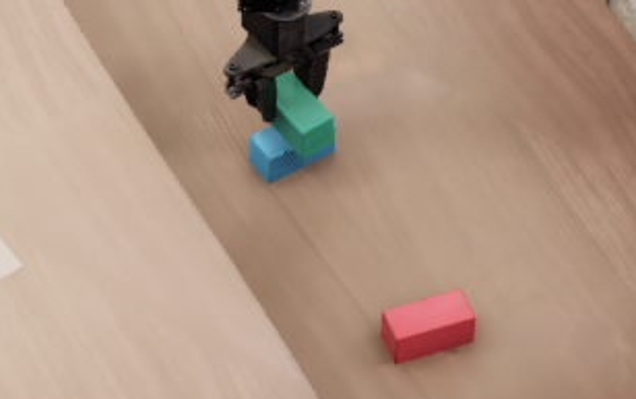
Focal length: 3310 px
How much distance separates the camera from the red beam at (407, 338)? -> 2.35 meters
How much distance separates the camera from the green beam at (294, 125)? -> 2.42 meters
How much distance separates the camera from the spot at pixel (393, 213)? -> 2.45 meters
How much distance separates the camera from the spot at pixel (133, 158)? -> 2.32 meters
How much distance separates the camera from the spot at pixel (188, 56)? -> 2.55 meters
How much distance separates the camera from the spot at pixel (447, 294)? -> 2.37 meters
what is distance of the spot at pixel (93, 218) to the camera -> 2.28 meters
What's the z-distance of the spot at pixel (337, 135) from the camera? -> 2.50 meters
